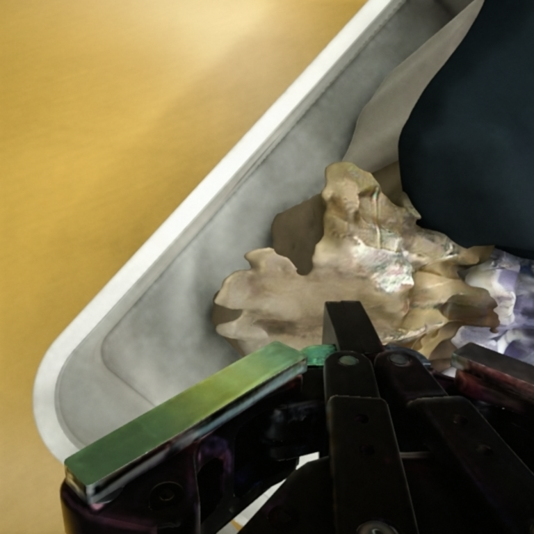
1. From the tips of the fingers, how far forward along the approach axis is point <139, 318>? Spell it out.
Thirteen centimetres.
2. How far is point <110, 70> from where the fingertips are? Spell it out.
Twenty-four centimetres.
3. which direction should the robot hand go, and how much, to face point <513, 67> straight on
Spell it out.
Right seven centimetres, up eight centimetres.
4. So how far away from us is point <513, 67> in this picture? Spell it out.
Twenty centimetres.
